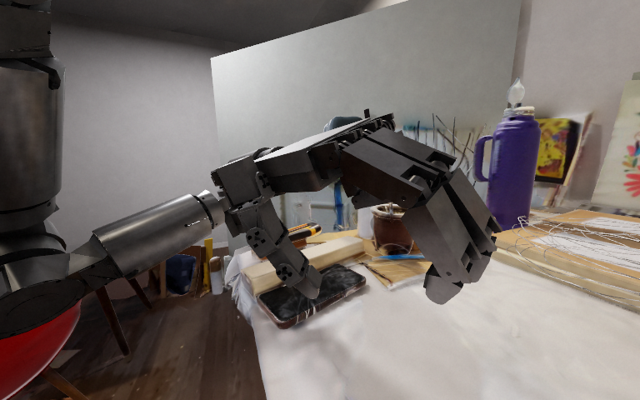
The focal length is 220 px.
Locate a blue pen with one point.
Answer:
(395,258)

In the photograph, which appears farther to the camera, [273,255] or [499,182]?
[499,182]

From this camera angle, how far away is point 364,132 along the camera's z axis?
16.9 centimetres

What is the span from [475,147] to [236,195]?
637mm

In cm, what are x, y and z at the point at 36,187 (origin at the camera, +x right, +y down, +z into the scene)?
(-24.7, -1.1, 19.3)

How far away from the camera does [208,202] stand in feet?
1.066

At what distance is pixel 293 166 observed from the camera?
6.76 inches

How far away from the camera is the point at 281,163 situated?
18.1cm

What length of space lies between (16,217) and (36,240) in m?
0.047

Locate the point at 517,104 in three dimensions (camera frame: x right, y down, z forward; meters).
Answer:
(0.485, -0.234, 0.542)

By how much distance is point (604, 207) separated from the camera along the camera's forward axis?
2.332 feet

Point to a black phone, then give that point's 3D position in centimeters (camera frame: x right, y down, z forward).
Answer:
(339, 285), at (3.1, 13.3, 34.5)

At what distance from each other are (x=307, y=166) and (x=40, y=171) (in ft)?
0.760

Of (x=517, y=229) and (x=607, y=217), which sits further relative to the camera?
(x=607, y=217)

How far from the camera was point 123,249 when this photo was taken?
246mm

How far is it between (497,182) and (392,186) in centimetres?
59.6

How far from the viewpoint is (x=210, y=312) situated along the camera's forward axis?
176.4 centimetres

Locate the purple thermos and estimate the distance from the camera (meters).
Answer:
(511, 191), 0.542 meters

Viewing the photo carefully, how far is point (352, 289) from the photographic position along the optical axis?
339 mm

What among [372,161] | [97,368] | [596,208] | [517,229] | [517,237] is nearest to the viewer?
[372,161]
